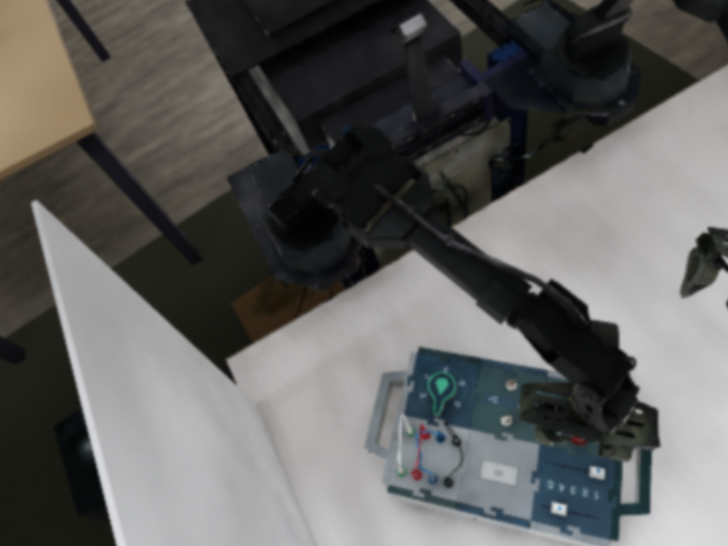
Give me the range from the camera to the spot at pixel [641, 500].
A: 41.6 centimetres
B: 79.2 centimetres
B
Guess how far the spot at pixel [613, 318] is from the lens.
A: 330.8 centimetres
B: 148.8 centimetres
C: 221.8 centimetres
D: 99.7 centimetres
D
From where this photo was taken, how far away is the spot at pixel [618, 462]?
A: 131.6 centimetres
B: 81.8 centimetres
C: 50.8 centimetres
B
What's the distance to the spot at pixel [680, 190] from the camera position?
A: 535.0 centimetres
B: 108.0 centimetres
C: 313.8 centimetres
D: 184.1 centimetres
B
